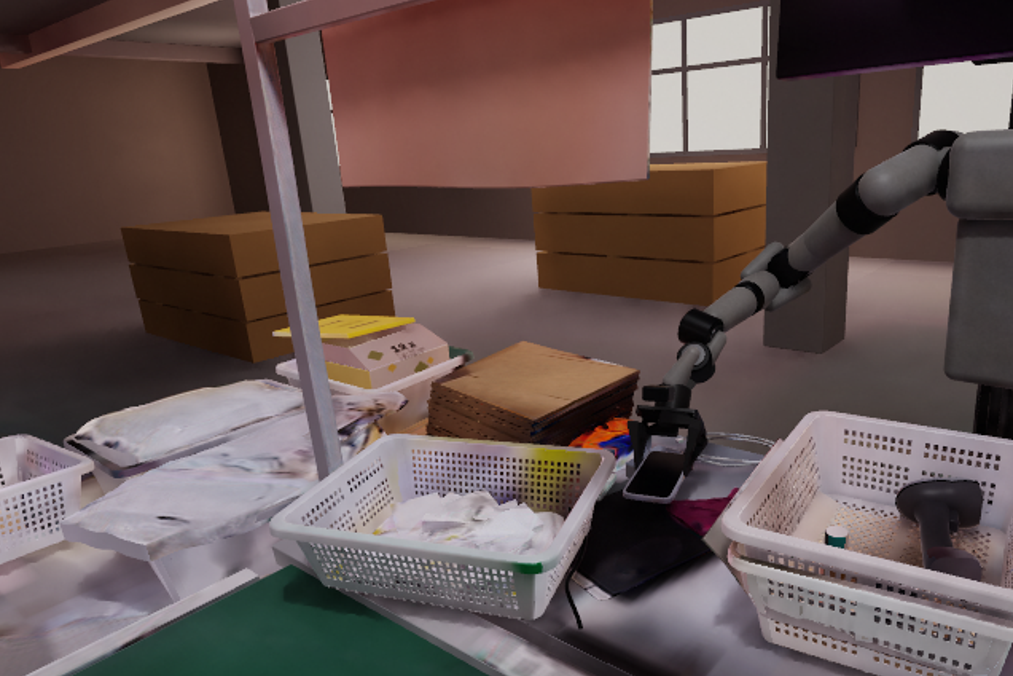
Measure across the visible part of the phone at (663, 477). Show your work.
Real size ~ 7.9 cm
Edges: (633, 474), (683, 479)
Size in the image = sqrt((683 - 633)**2 + (479 - 474)**2) = 50 px
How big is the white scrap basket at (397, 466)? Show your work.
Real size ~ 41.1 cm
Edges: (279, 512), (584, 536)
Size in the image = sqrt((584 - 279)**2 + (536 - 512)**2) = 306 px
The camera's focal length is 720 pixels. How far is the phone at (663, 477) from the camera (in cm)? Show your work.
Depth = focal length * real size / size in the image = 720 * 7.9 / 50 = 113.8 cm
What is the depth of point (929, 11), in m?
0.518
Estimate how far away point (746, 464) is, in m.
1.255
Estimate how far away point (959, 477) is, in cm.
95.9
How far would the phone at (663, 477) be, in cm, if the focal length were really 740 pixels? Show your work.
Depth = focal length * real size / size in the image = 740 * 7.9 / 50 = 116.9 cm
